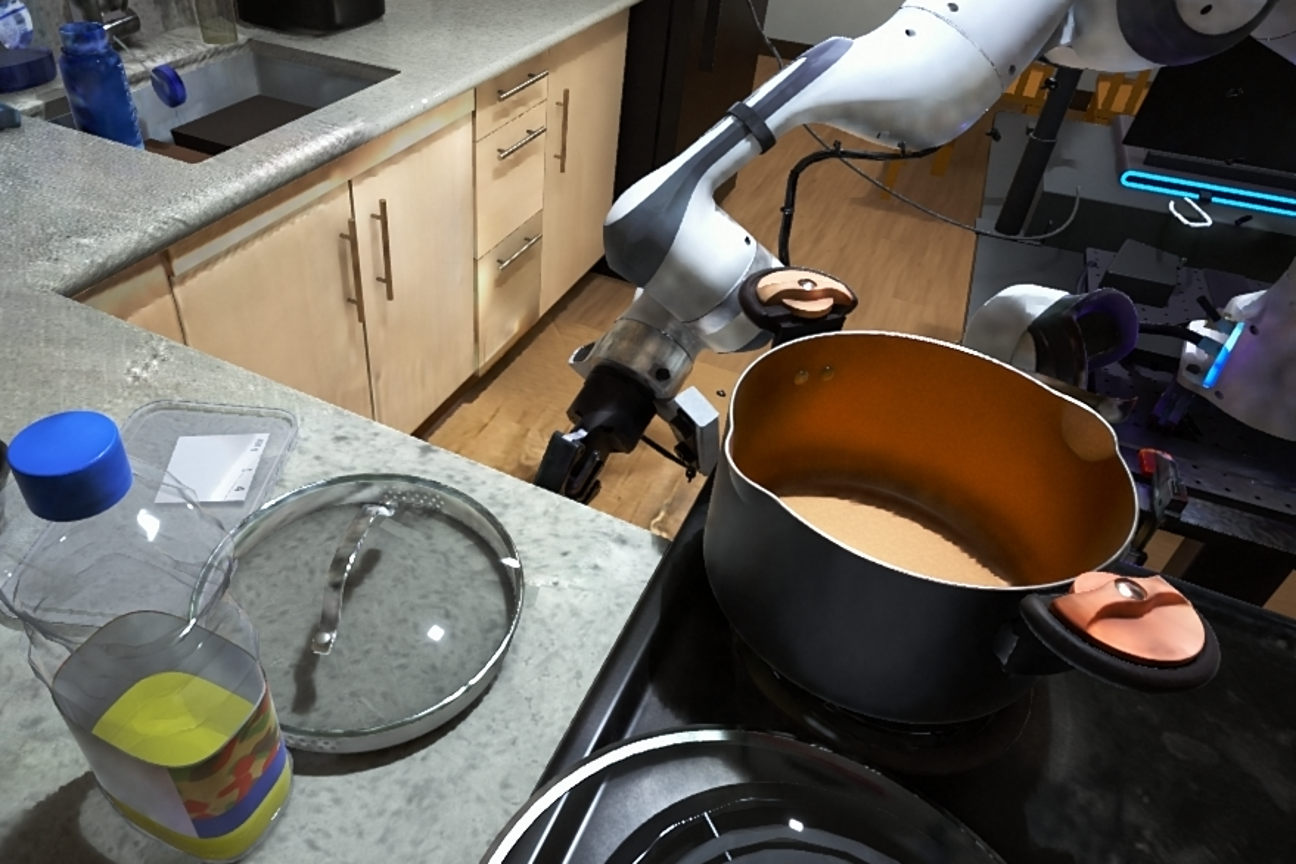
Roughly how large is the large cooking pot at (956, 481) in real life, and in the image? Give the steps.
Real size: about 29.3 cm
Edges: (724, 434), (1208, 681)
Size in the image = sqrt((1208 - 724)^2 + (681 - 434)^2) = 543 px
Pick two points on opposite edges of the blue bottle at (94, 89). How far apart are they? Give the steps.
Real size: about 9.6 cm
Edges: (66, 97), (128, 81)
Size in the image = sqrt((128 - 66)^2 + (97 - 81)^2) = 64 px
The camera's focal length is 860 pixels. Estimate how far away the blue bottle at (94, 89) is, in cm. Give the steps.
Distance = focal length * real size / size in the image = 860 * 9.6 / 64 = 129.0 cm
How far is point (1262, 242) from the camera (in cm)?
117.7
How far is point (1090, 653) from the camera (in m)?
0.367
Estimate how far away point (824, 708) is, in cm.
50.6
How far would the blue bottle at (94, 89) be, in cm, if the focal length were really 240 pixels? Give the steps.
Distance = focal length * real size / size in the image = 240 * 9.6 / 64 = 36.0 cm
